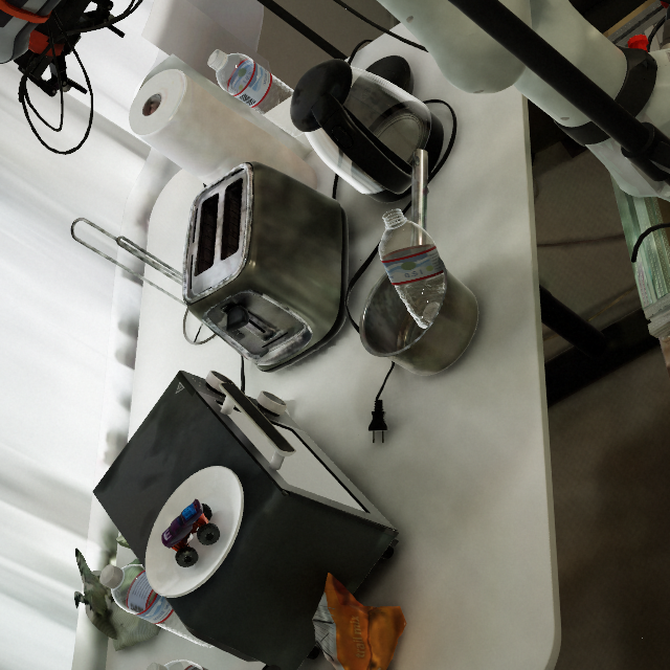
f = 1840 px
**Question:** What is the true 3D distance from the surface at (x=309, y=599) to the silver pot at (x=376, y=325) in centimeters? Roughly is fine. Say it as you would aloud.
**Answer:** forty centimetres

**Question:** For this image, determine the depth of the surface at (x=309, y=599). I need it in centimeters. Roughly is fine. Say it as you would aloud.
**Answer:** two hundred twenty-six centimetres

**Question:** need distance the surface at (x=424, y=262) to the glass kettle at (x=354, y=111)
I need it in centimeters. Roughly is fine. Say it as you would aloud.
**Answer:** twenty-nine centimetres

